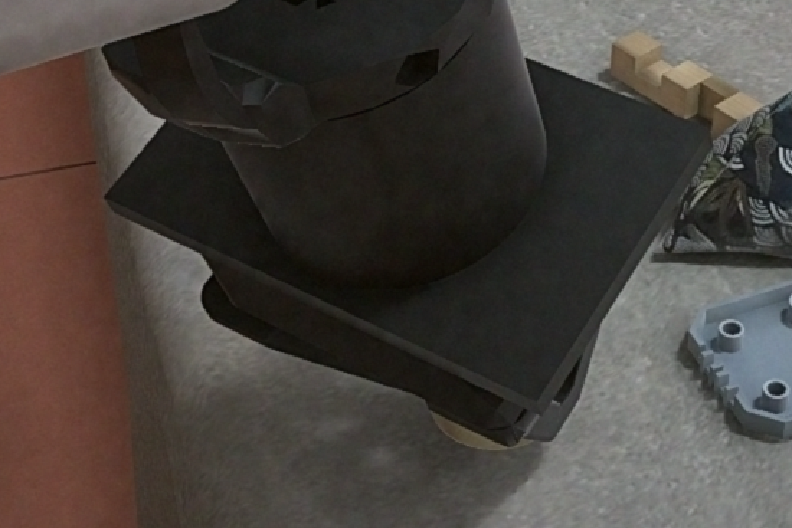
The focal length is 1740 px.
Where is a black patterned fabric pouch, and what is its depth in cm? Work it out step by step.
Position in the image: (779, 200)
Opposite edges: (751, 251), (757, 109)
Apparent size = √((757 - 751)² + (251 - 109)²) = 142 px
True size ≈ 3.9 cm
Depth = focal length · true size / apparent size = 1740 · 3.9 / 142 = 47.8 cm
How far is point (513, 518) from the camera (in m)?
0.41
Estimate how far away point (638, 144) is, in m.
0.34
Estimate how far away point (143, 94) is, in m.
0.27
